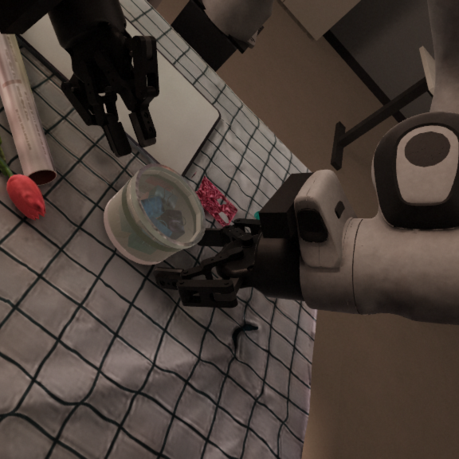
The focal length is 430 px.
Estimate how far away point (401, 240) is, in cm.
34.9
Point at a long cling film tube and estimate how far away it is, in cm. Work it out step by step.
Position in the image: (14, 97)
Opposite edges: (0, 94), (30, 85)
Size in the image = √((30 − 0)² + (94 − 85)²) = 31 px
Physical size ≈ 3.3 cm
Distance from the camera = focal length × physical size / size in the image = 430 × 3.3 / 31 = 45.8 cm
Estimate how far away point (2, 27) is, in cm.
42.2
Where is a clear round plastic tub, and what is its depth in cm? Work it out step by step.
Position in the image: (119, 215)
Opposite edges: (114, 196), (158, 262)
Size in the image = √((158 − 114)² + (262 − 196)²) = 79 px
Physical size ≈ 9.0 cm
Distance from the camera = focal length × physical size / size in the image = 430 × 9.0 / 79 = 49.0 cm
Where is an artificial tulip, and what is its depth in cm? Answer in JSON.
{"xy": [20, 186], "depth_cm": 41.0}
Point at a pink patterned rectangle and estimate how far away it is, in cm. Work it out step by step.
Position in the image: (208, 195)
Opposite edges: (199, 187), (231, 219)
Size in the image = √((231 − 199)² + (219 − 187)²) = 45 px
Physical size ≈ 6.8 cm
Distance from the camera = focal length × physical size / size in the image = 430 × 6.8 / 45 = 65.0 cm
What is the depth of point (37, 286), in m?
0.402
